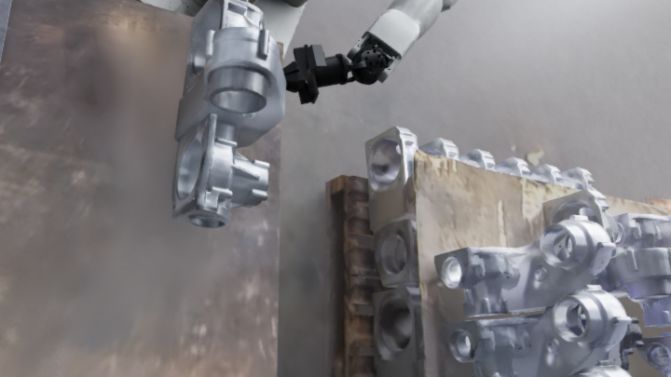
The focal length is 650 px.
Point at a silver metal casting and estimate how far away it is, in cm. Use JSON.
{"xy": [249, 99], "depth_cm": 114.1}
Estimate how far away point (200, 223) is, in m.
1.212
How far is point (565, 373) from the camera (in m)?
1.439
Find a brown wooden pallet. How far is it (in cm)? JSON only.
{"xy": [340, 360], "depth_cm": 182.6}
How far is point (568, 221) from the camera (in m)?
1.496
